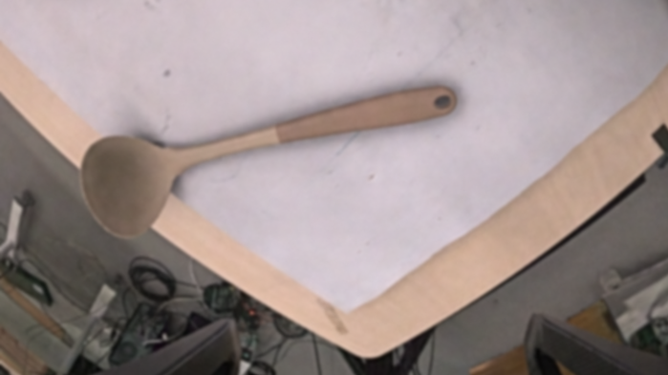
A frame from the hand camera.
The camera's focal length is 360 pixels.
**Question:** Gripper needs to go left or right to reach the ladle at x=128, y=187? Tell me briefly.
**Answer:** My answer: left.

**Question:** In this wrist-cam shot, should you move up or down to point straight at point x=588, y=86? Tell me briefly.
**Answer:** Shift up, then it points at point x=588, y=86.

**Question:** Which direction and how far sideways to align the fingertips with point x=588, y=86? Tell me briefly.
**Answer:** Roughly 16.6 centimeters to the right.

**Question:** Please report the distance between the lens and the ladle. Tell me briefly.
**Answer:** It's roughly 26.5 centimeters from the lens.

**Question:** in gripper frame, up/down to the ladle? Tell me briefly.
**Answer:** That's 0.2 centimeters up, gripper frame.

